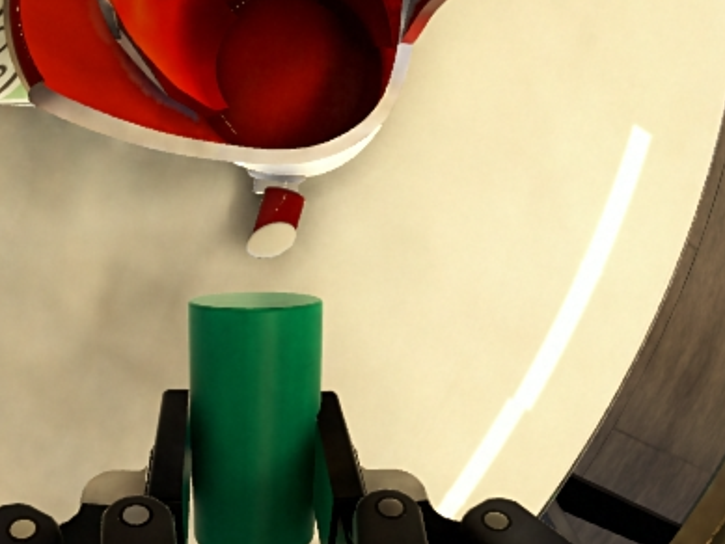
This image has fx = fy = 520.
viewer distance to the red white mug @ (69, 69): 3.4 inches
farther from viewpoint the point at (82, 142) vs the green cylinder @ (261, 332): The point at (82, 142)
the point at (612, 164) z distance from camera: 7.6 inches
